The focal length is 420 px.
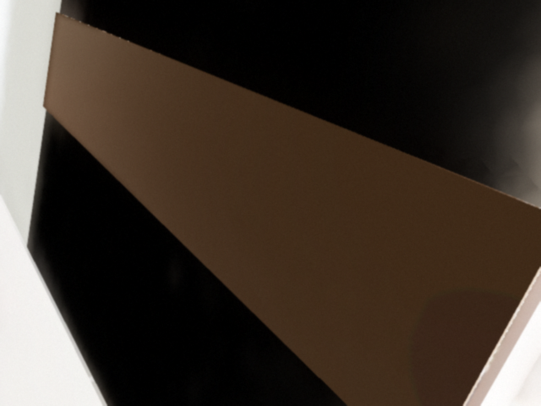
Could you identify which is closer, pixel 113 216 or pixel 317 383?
pixel 317 383

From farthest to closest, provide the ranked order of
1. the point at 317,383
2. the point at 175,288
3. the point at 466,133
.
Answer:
the point at 175,288
the point at 317,383
the point at 466,133

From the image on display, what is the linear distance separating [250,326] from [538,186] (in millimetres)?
715

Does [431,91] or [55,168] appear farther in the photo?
[55,168]

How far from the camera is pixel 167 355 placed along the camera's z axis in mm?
1355

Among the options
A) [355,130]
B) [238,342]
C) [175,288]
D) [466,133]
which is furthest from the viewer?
[175,288]

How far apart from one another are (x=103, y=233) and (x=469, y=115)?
4.845 feet

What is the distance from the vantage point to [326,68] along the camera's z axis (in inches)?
35.29

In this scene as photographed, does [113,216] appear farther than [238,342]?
Yes

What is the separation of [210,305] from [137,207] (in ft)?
1.720

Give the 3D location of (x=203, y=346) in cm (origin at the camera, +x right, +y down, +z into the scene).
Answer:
(-19.3, 41.2, 121.4)

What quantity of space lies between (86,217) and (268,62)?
123.2 cm

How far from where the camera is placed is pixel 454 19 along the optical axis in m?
0.702

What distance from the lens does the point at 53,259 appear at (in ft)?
7.170

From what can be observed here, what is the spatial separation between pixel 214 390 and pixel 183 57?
983 mm

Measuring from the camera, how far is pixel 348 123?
33.63 inches

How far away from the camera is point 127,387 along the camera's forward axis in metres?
1.562

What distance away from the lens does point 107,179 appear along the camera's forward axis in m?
1.705

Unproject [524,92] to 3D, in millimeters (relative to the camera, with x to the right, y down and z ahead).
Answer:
(377, -164, 626)

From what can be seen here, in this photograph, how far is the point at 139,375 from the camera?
1.496 metres

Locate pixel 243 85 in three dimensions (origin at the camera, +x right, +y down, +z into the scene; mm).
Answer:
(-71, -306, 1096)

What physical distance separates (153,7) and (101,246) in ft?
3.106

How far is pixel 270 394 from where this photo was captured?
1.010m
